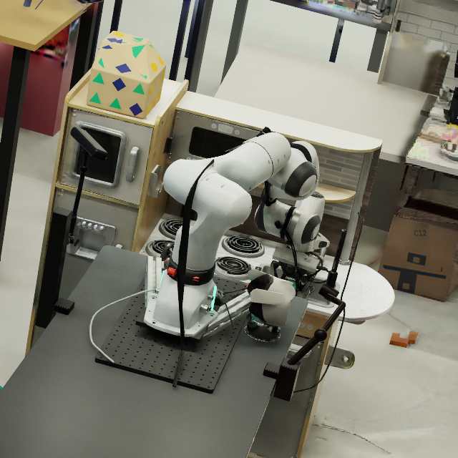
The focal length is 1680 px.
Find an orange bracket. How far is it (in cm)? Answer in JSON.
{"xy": [404, 342], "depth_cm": 604.8}
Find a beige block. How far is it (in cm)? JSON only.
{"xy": [133, 84], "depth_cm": 478.8}
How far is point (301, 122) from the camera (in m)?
5.10
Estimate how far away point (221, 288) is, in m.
4.61
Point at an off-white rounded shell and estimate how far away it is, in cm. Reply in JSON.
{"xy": [273, 313], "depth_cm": 432.9}
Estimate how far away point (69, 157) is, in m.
4.91
